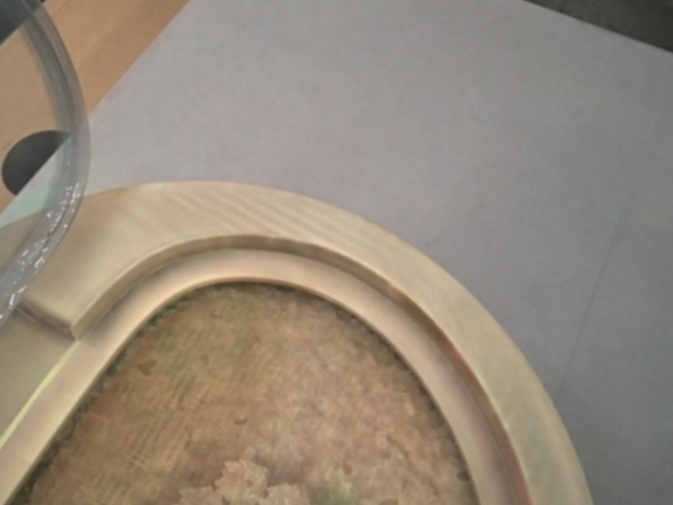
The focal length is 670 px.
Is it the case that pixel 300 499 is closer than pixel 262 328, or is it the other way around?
pixel 300 499

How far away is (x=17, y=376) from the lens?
16.5 centimetres

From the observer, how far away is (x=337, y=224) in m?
0.183

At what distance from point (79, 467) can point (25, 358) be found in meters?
0.031

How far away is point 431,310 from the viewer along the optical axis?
0.568ft

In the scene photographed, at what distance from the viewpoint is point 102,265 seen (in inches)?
6.85

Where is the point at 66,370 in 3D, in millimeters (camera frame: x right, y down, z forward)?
(-69, 30, 167)

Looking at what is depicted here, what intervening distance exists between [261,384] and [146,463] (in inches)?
1.36

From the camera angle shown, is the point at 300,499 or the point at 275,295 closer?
the point at 300,499

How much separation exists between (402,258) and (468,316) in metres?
0.023

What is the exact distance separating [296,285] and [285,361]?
2.1 centimetres

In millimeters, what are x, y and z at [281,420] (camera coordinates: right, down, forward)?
(-14, 43, 169)

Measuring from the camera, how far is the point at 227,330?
7.07 inches

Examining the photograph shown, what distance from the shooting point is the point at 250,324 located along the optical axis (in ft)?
0.594

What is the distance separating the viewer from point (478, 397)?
0.549ft

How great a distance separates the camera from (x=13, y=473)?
0.154 meters

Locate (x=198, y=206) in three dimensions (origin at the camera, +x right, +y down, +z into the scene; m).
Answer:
(-0.038, -0.013, 0.184)

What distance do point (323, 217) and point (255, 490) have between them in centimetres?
7.3

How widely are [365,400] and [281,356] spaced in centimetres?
2.5

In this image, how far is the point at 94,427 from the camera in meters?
0.165
